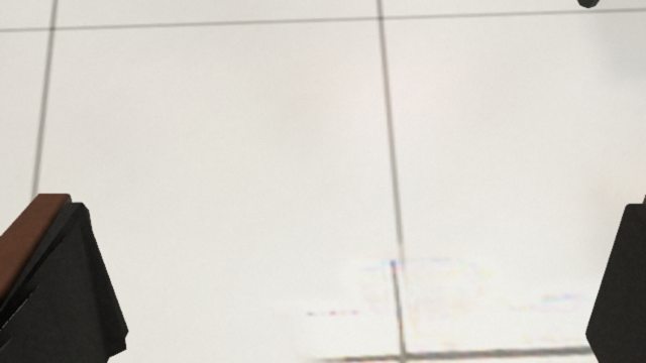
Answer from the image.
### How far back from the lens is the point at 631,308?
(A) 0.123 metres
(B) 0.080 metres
(B) 0.080 metres

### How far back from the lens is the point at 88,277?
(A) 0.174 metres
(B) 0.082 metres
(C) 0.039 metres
(B) 0.082 metres

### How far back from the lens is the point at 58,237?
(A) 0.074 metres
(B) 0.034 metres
(A) 0.074 metres

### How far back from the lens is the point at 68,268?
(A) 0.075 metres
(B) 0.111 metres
(A) 0.075 metres

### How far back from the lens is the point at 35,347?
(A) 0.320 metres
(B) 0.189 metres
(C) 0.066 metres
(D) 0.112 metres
(C) 0.066 metres

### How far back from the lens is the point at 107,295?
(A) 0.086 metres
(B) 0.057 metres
(A) 0.086 metres

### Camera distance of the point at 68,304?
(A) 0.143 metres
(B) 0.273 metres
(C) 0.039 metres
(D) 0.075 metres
(D) 0.075 metres

